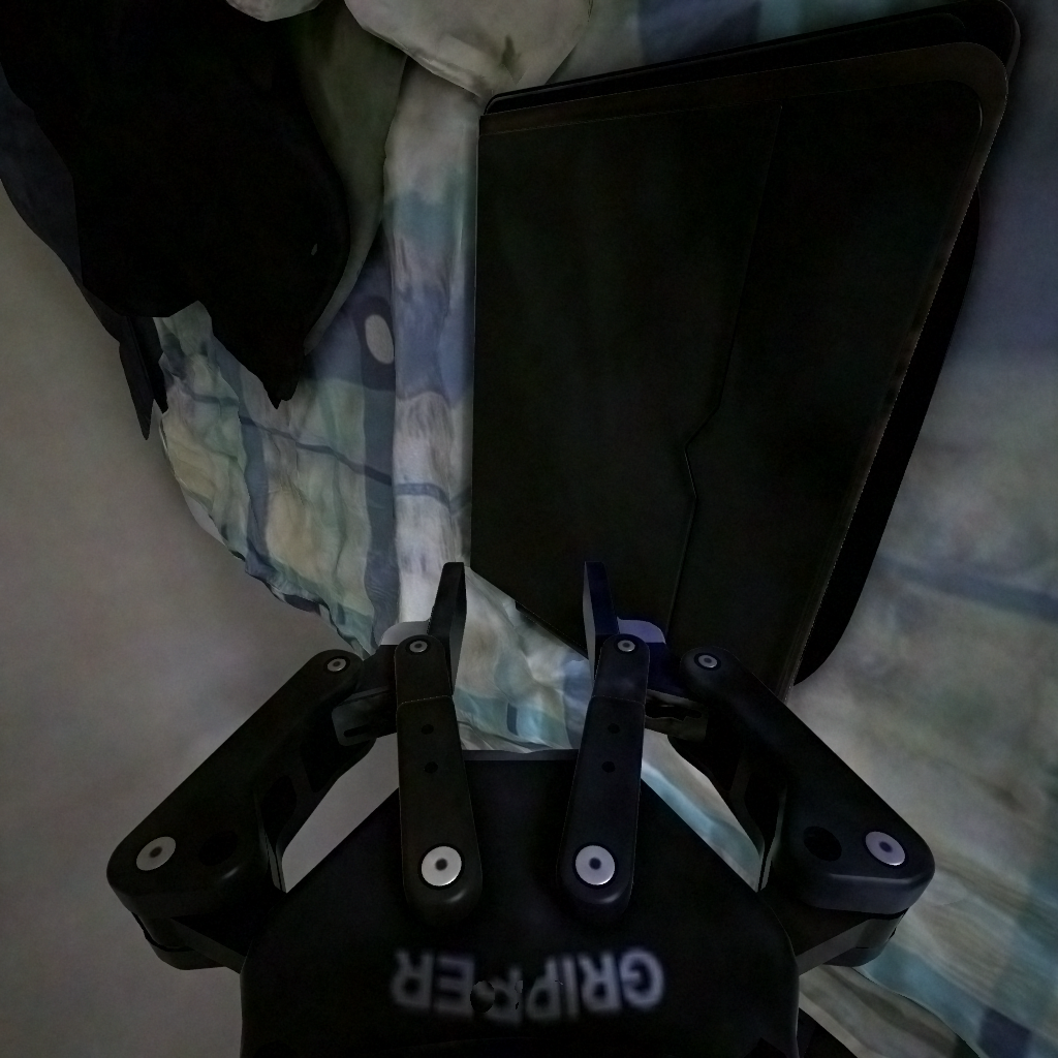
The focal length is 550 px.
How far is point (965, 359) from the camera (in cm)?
18.0
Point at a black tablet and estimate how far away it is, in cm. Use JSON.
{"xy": [696, 279], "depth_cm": 21.9}
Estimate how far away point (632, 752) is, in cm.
10.3
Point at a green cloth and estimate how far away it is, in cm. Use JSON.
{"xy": [362, 64], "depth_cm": 29.9}
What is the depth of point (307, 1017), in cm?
7.4
